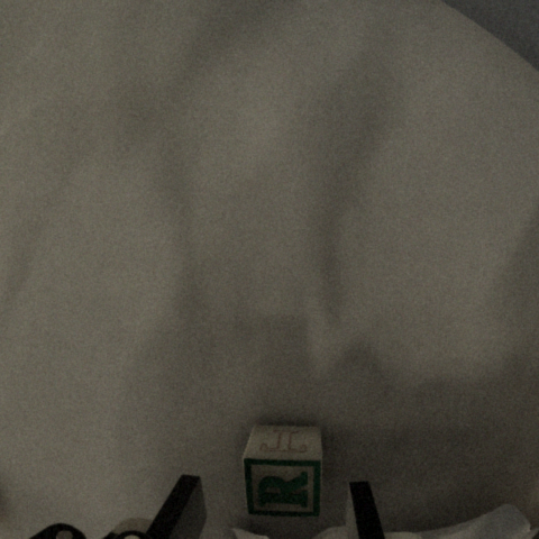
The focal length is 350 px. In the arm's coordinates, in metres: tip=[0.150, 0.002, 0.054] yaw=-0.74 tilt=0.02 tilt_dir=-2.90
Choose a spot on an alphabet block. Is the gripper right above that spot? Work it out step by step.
Alphabet block: pixel (286, 462)
Spot straight below the gripper: (277, 487)
Gap right in the image ≈ 0.004 m
Gap up in the image ≈ 0.012 m
Image right, in the arm's axes = (cos(yaw), sin(yaw)) = (cos(-0.74), sin(-0.74)) = (0.738, -0.674)
Image up, in the arm's axes = (-sin(yaw), cos(yaw)) = (0.674, 0.738)
Move = gap right * image right + gap up * image up = 0.004 * (0.738, -0.674) + 0.012 * (0.674, 0.738) = (0.011, 0.006) m
Target = tip + move = (0.150, 0.002) + (0.011, 0.006) = (0.161, 0.008) m
Distance to move = sqrt(0.011^2 + 0.006^2) = 0.013 m
Lined up (within 0.02 m)? 0.013 < 0.02, so yes
